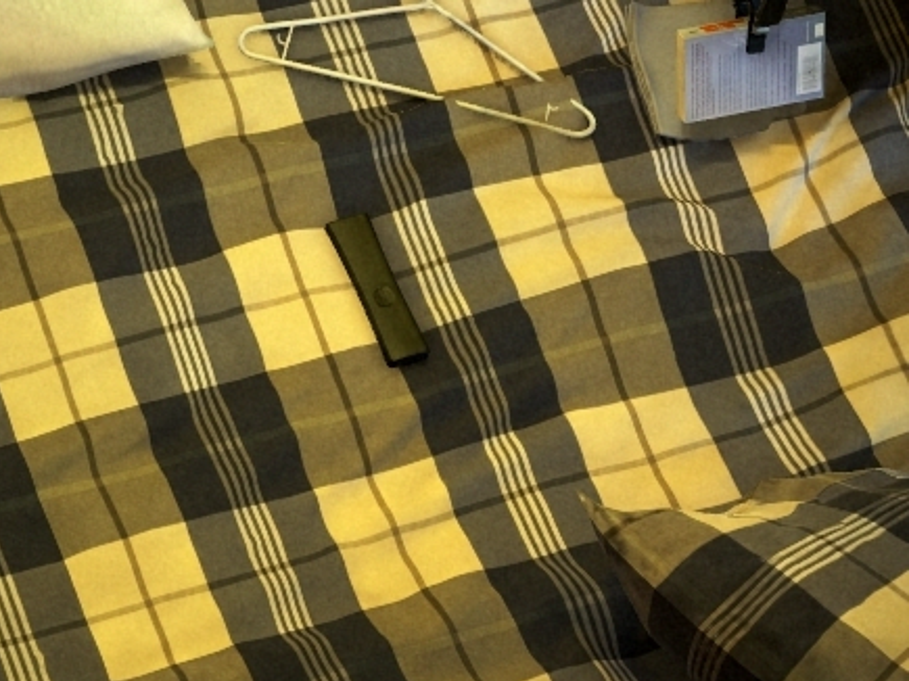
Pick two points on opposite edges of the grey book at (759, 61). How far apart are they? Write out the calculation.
Physical span ≈ 17.6 cm
Edges: (677, 77), (825, 49)
Apparent span = √((825 − 677)² + (77 − 49)²) = 151 px
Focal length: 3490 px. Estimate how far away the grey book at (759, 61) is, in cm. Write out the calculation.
Depth = focal length × physical span / apparent span = 3490 × 17.6 / 151 = 406.8 cm
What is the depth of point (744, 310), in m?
3.932
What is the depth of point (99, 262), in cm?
381.2
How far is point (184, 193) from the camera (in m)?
3.881
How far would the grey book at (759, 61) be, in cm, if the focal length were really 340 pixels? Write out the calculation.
Depth = focal length × physical span / apparent span = 340 × 17.6 / 151 = 39.6 cm
